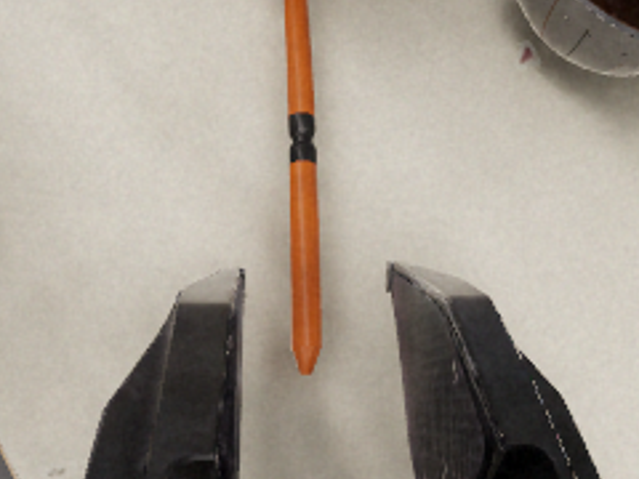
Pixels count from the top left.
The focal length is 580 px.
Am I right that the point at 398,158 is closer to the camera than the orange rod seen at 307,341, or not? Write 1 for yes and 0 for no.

0

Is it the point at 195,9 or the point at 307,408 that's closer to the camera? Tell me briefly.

The point at 307,408.

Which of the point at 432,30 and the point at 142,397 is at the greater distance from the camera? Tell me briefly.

The point at 432,30, by depth.

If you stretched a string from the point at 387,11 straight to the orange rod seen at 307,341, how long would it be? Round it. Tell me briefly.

I'd say 10 centimeters.

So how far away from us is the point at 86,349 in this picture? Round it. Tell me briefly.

Close to 12 centimeters.

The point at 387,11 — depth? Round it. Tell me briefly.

Its depth is about 16 centimeters.

